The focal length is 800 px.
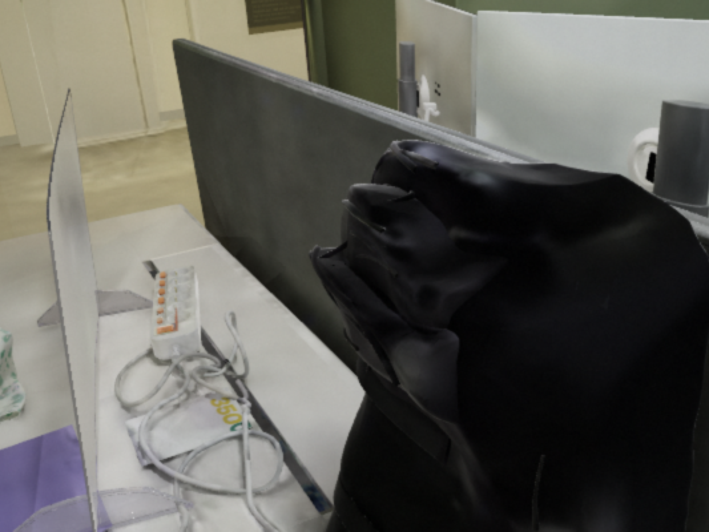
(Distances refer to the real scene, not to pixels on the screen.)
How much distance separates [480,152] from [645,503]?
391 millimetres

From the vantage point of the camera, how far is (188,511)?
3.146 ft

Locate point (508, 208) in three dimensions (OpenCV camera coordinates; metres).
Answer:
(0.113, -0.042, 0.583)

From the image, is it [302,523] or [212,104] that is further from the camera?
[212,104]

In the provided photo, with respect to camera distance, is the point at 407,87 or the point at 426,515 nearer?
the point at 426,515

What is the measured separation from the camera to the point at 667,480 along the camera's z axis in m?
0.592

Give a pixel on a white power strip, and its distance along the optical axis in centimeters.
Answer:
[177, 299], 143.1 centimeters

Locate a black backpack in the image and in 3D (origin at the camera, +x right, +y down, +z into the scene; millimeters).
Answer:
(563, 422), at (143, 107, 546)

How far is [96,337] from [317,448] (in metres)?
0.530

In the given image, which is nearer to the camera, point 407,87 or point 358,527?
point 358,527

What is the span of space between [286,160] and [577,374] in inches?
36.35

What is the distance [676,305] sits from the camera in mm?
538

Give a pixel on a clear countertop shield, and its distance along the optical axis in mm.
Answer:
(133, 502), 936 mm

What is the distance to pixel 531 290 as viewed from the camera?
554mm

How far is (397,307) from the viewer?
1.995 ft

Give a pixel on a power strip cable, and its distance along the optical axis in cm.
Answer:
[178,367], 123.0 cm

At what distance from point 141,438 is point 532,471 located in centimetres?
63.8

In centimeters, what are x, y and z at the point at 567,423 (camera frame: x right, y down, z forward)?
(14.6, 10.8, 54.5)

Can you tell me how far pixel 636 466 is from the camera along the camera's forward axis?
1.864ft

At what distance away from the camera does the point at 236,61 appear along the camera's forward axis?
4.926ft

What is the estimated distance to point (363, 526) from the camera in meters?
0.745
